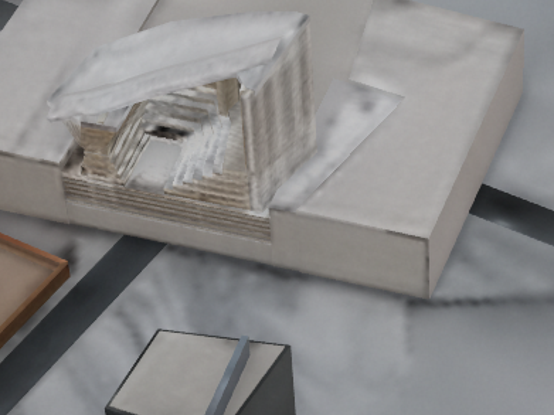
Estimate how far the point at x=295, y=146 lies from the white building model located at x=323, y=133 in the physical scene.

Going straight from the white building model located at x=323, y=133 to the point at x=295, y=146 covers 0.07 m.

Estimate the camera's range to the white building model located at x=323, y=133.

In this image, the depth of the white building model located at x=323, y=133 is roughly 2.45 m.

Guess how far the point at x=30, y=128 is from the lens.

The camera sees the point at x=30, y=128 at a depth of 2.47 m.

